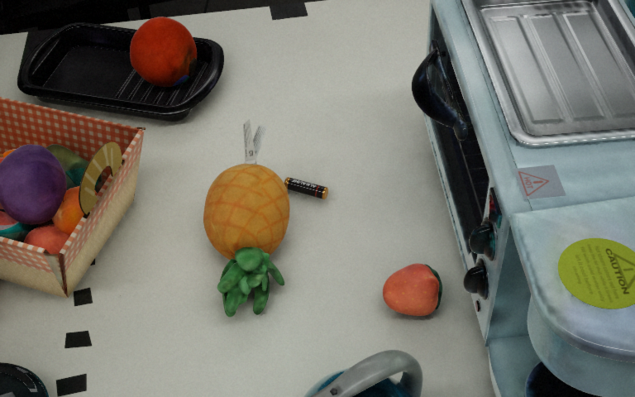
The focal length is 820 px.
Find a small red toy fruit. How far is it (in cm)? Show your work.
Position in the image: (406, 294)
Edges: (383, 289), (442, 289)
Apparent span = 442 - 383 = 59 px
Real span ≈ 5.6 cm
Distance = focal length × real span / apparent span = 820 × 5.6 / 59 = 77.8 cm
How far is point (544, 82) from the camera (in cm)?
72.8
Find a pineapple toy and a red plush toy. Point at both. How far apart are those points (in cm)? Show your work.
Pineapple toy: pixel (243, 222), depth ≈ 80.2 cm
Red plush toy: pixel (159, 44), depth ≈ 98.9 cm
Offset in the image plane ≈ 23.9 cm
Depth offset = 98.9 - 80.2 = 18.7 cm
Straight-line distance = √(offset in the image plane² + depth offset²) = √(23.9² + 18.7²) = 30.3 cm
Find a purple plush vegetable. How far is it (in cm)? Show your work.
Position in the image: (21, 178)
Edges: (33, 144), (33, 224)
Apparent span = 224 - 144 = 80 px
Real span ≈ 7.9 cm
Distance = focal length × real span / apparent span = 820 × 7.9 / 80 = 81.0 cm
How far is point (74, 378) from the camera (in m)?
0.767
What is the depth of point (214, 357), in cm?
77.7
